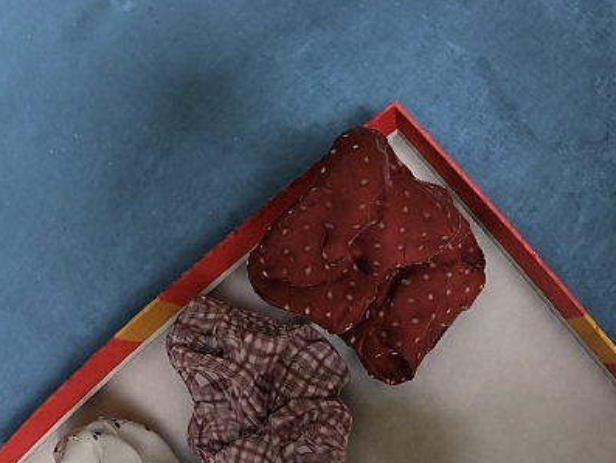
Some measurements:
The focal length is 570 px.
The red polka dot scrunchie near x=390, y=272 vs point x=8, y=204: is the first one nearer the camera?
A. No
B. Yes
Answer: B
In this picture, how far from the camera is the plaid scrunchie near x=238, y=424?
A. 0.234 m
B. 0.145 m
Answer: A
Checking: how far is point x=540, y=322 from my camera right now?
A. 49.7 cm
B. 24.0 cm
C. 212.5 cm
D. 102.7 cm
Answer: B
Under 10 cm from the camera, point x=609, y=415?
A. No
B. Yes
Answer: A
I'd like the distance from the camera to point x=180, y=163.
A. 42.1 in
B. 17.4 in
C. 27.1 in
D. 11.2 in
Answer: D
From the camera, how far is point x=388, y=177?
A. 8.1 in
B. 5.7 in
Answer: A
